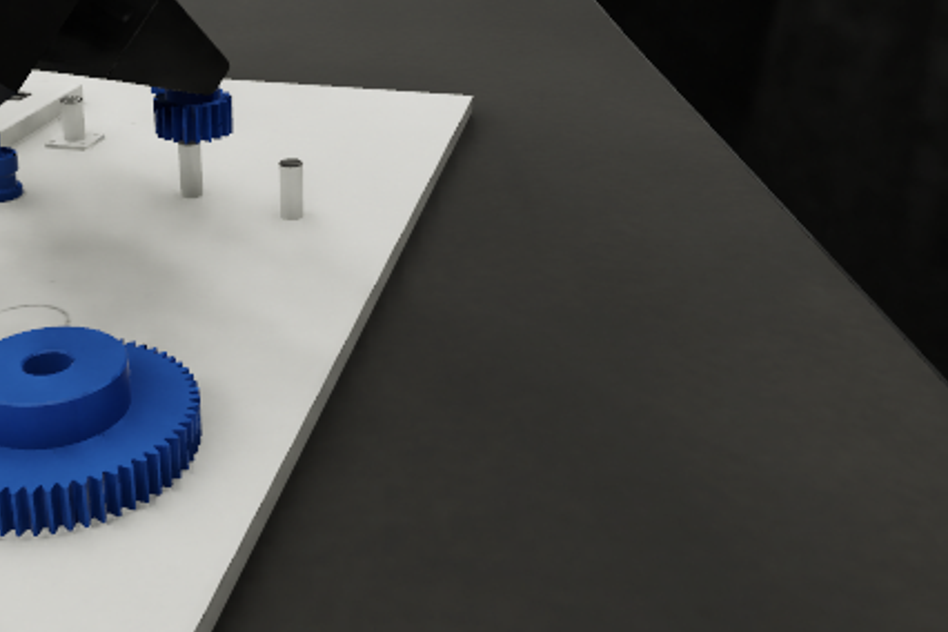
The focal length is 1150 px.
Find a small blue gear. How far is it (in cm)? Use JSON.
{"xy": [168, 105], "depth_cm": 32.4}
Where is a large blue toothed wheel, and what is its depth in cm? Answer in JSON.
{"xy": [52, 435], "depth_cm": 23.1}
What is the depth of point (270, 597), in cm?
21.8
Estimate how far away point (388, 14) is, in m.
0.703
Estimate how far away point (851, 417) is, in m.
0.279
